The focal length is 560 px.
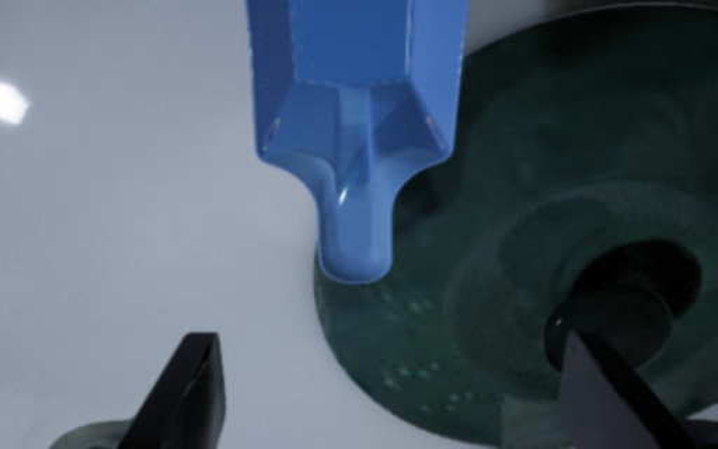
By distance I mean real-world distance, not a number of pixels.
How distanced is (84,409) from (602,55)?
306mm

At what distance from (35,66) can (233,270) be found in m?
0.111

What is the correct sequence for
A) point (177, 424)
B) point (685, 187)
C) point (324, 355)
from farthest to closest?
point (324, 355)
point (685, 187)
point (177, 424)

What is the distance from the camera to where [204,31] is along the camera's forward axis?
19.6cm

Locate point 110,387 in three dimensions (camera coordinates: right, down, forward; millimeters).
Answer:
(-133, 87, 296)

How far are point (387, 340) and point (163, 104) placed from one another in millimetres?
143

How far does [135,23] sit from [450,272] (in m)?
0.154

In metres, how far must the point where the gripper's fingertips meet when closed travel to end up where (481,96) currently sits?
0.112

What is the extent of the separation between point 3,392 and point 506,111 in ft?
0.958

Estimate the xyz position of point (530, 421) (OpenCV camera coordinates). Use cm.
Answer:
(9.1, 10.5, 29.6)

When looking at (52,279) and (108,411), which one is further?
(108,411)

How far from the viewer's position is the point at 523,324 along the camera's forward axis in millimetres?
259

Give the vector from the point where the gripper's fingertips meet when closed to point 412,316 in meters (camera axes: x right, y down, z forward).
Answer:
(0.018, 0.013, 0.125)

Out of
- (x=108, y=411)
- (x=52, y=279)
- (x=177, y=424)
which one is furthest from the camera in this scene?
(x=108, y=411)

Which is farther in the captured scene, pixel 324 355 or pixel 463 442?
pixel 463 442

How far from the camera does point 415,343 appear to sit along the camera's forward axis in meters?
0.262

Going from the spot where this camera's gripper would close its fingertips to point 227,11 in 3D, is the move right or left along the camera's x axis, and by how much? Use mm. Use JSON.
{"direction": "left", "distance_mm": 52}

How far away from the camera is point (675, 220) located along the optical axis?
0.743 ft

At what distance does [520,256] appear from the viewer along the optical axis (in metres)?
0.237

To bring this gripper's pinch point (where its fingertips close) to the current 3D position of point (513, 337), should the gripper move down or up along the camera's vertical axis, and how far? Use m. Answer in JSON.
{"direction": "down", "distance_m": 0.025}

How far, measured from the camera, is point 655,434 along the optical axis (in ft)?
0.274

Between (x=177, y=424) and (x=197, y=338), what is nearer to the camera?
(x=177, y=424)

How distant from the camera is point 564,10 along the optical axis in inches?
7.65

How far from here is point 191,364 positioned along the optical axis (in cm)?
10.3

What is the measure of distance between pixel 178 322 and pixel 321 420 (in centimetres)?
10.1

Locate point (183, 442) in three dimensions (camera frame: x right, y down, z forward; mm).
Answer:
(-29, 36, 92)

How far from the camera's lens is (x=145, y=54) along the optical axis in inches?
7.89
